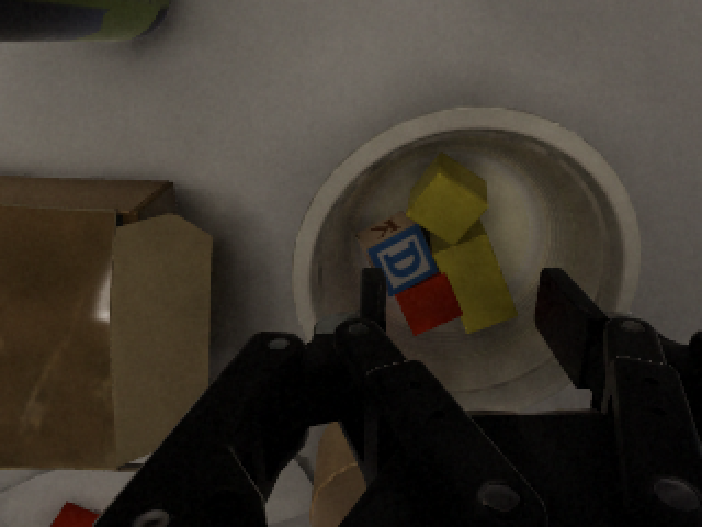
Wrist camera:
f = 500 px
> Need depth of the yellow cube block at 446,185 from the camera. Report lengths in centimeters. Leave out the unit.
22.2
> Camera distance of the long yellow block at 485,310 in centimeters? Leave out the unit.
25.5
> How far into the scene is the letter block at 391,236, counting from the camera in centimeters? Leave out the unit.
24.0
